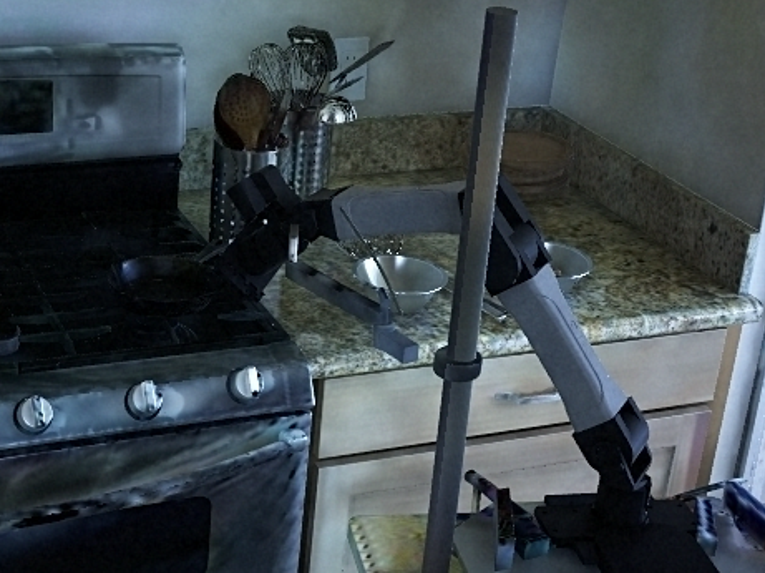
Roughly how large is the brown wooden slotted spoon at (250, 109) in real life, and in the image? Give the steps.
Real size ~ 10.3 cm
Endpoints: (229, 77), (265, 131)
Apparent size = sqrt((265 - 229)**2 + (131 - 77)**2) = 65 px
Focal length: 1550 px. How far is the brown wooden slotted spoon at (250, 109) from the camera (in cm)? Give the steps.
Depth = focal length * real size / apparent size = 1550 * 10.3 / 65 = 245.6 cm
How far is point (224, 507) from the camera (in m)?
2.08
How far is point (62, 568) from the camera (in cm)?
202.5
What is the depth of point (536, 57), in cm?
283.3
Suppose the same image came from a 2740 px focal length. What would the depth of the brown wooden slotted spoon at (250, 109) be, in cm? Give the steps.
Depth = focal length * real size / apparent size = 2740 * 10.3 / 65 = 434.2 cm
